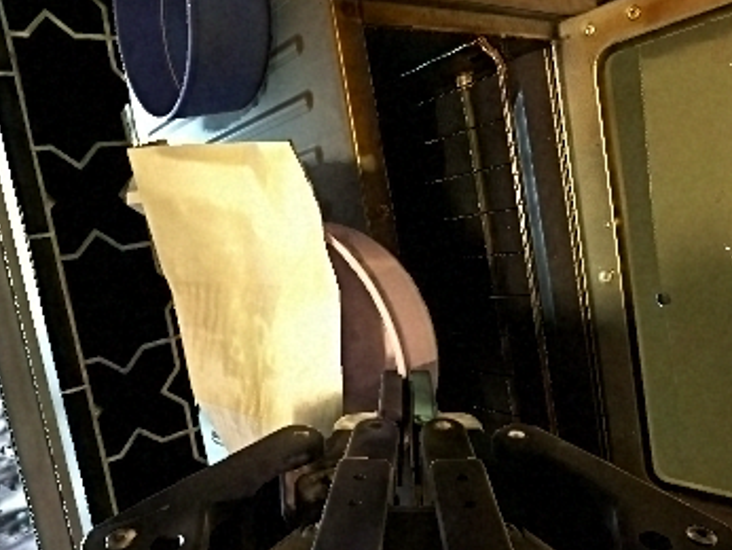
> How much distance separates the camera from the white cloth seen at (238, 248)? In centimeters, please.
Approximately 22.7 centimeters.
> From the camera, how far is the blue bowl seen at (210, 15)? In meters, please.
It's roughly 0.303 meters from the lens.
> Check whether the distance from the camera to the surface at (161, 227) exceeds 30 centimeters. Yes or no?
No
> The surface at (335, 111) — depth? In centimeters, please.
30.6 centimeters, roughly.
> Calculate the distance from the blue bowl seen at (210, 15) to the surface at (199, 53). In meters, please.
approx 0.019 meters
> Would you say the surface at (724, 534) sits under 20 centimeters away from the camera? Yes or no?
Yes
